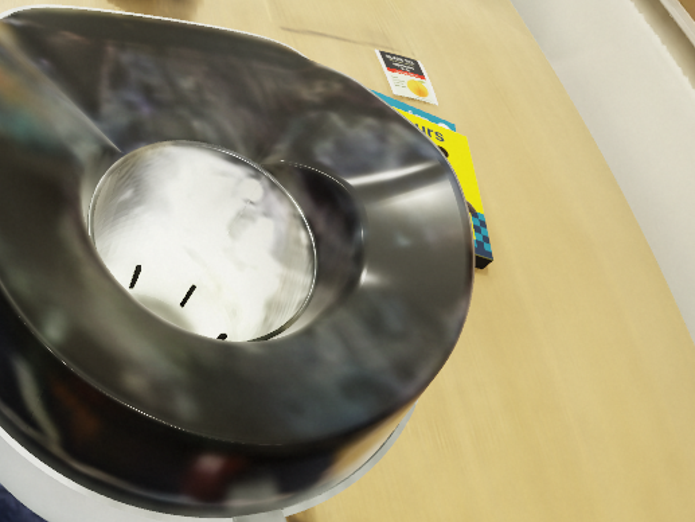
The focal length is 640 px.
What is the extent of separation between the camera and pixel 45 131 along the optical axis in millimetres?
131

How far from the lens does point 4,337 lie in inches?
4.00

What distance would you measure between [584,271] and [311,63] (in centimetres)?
44.8

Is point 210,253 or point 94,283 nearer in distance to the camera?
point 94,283

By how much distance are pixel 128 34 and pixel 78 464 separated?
13.7cm

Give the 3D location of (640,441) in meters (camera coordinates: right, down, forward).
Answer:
(0.256, 0.157, 0.507)

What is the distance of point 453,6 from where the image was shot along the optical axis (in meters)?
0.767

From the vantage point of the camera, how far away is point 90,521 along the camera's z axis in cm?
14.8

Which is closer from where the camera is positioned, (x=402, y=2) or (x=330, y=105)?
(x=330, y=105)

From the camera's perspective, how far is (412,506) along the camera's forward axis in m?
0.371

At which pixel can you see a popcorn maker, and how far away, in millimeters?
[248,295], 207 millimeters

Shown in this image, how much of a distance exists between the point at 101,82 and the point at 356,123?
0.252ft

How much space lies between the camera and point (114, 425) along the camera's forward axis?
0.343ft

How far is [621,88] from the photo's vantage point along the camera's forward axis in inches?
30.31

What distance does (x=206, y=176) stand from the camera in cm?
18.5

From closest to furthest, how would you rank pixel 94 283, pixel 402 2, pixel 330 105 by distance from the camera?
1. pixel 94 283
2. pixel 330 105
3. pixel 402 2

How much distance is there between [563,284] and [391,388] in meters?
0.470

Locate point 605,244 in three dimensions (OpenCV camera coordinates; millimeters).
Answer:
(271, -17, 640)
